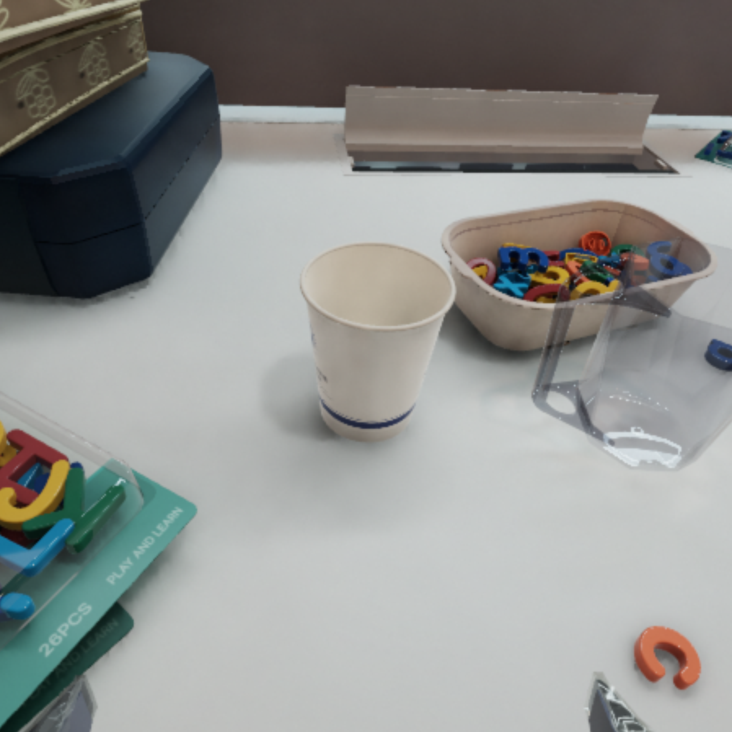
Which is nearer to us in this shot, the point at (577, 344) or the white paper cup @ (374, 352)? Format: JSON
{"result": "white paper cup @ (374, 352)"}

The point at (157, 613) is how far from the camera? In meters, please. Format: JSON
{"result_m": 0.234}

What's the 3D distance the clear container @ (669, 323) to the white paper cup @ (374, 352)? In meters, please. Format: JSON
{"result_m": 0.127}

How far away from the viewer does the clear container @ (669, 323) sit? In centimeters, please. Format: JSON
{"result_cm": 24.3}

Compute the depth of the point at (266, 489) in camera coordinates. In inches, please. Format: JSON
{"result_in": 11.1}

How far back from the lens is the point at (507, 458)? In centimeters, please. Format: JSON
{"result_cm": 30.6}

